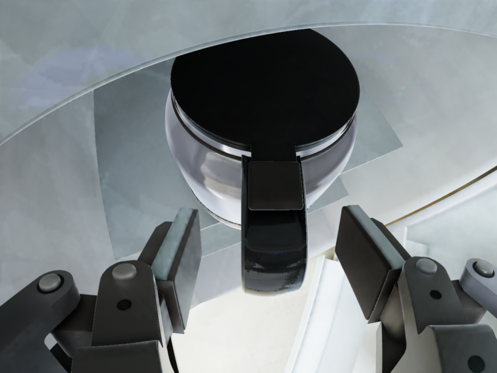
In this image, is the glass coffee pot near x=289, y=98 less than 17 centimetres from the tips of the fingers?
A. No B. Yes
B
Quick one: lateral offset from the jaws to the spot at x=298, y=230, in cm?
Right 1.4 centimetres.
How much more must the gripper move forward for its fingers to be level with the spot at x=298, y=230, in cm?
1.2 centimetres.
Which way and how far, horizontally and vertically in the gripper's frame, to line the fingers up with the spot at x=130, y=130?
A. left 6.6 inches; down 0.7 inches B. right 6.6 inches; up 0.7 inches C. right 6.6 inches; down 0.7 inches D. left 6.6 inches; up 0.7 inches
D
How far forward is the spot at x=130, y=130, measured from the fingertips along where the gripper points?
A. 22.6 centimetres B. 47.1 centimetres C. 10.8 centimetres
A
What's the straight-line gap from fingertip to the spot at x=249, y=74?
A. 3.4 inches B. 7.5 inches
A
